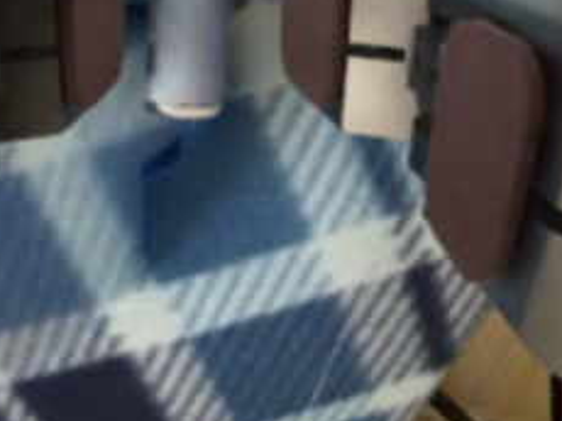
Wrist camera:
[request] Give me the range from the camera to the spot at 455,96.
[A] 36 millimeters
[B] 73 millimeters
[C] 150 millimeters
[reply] B
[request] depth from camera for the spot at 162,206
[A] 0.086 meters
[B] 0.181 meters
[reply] B
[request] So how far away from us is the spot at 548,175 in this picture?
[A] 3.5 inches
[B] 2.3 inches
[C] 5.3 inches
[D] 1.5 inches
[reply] B
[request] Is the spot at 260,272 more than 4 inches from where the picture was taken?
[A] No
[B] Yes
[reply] B
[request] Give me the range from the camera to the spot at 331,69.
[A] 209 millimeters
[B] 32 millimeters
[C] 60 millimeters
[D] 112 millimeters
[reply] D
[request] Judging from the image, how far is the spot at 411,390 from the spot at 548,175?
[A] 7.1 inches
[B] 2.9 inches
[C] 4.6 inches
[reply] A
